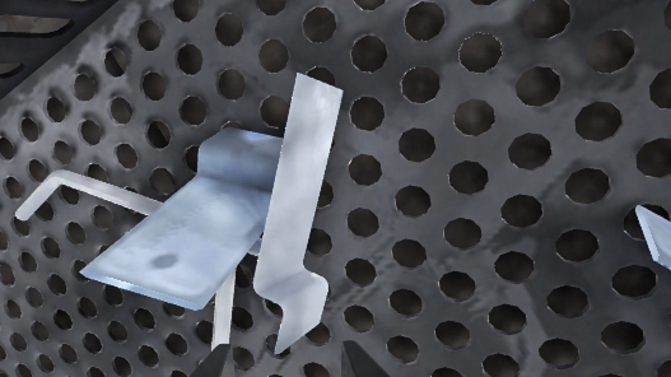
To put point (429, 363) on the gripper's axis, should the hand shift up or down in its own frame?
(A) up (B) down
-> (B) down
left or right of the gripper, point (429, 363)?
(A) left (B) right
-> (B) right
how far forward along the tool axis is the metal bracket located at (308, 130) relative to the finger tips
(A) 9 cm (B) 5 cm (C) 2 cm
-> (C) 2 cm
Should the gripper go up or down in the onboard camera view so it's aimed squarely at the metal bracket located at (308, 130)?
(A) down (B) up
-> (B) up
